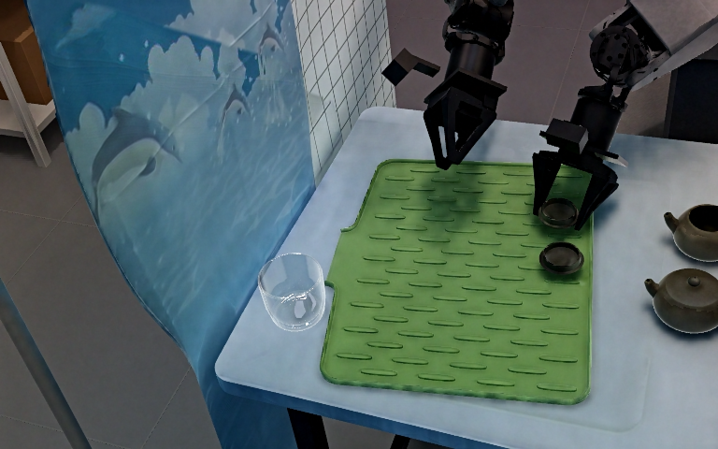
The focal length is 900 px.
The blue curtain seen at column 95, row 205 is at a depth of 84 centimeters.
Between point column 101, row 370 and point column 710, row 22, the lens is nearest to point column 710, row 22.
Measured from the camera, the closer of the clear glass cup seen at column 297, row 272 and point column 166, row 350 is the clear glass cup seen at column 297, row 272.
